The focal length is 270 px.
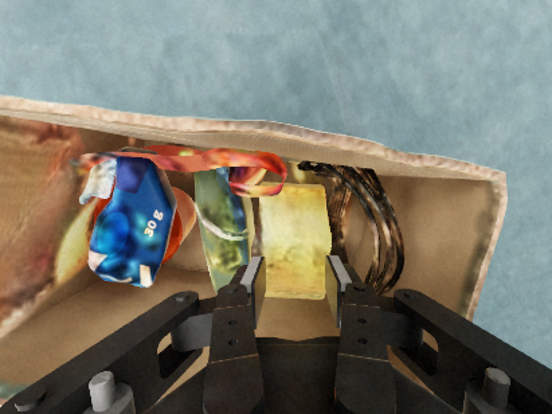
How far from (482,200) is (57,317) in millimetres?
250

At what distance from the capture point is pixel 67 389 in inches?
2.63

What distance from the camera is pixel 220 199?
191 millimetres

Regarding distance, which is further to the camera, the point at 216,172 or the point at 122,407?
the point at 216,172

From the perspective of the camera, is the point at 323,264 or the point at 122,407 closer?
the point at 122,407

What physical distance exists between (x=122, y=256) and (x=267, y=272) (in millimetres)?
99

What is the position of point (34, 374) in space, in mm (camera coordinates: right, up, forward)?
(-119, -83, 140)

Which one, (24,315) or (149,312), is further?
(24,315)

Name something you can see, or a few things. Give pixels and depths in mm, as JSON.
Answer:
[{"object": "dark coiled cord", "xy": [333, 206], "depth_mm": 250}]

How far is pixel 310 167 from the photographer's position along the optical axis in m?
0.189

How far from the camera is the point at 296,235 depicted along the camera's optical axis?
175 millimetres

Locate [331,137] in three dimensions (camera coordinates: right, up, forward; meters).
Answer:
(0.021, 0.026, 0.101)

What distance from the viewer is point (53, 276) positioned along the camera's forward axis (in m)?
0.184

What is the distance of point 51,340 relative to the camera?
0.161 meters

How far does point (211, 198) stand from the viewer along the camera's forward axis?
0.189 m

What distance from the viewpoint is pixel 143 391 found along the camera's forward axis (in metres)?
0.084

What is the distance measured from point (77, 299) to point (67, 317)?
0.071 feet

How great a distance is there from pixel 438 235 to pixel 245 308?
113mm
